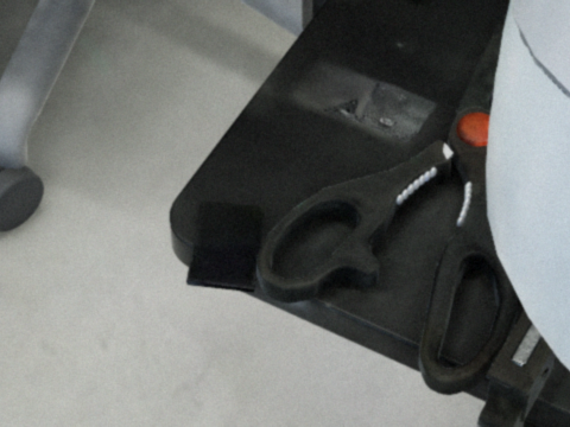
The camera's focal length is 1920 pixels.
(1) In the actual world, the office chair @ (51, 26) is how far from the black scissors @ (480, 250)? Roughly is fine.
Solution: 94cm
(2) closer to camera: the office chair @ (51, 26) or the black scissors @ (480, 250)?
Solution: The black scissors
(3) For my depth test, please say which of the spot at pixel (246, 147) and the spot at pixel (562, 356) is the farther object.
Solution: The spot at pixel (246, 147)
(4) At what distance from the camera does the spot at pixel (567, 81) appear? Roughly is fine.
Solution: 36cm
